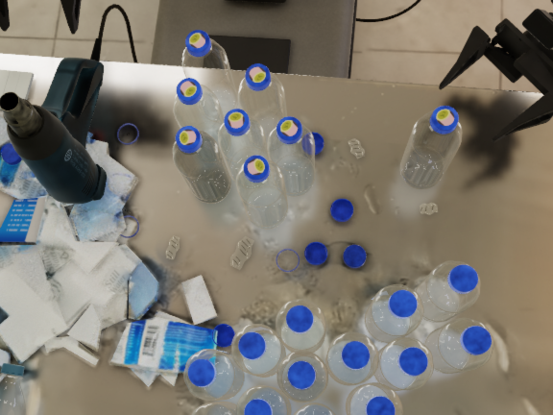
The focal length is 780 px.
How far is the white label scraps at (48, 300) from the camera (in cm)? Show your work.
True size ≈ 19.2 cm
Edges: (5, 342), (110, 242)
Size in pixels = √((110 − 5)² + (342 − 242)²) = 145 px
Depth = focal length × true size ÷ size in pixels = 780 × 19.2 ÷ 145 = 103.3 cm
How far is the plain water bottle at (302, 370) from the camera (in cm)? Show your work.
True size ≈ 5.4 cm
Edges: (302, 350), (302, 402)
Size in pixels = 402 − 350 = 52 px
Depth = focal length × true size ÷ size in pixels = 780 × 5.4 ÷ 52 = 81.0 cm
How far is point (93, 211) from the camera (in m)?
1.06
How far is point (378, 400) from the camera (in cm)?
77.7
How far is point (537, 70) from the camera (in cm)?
88.9
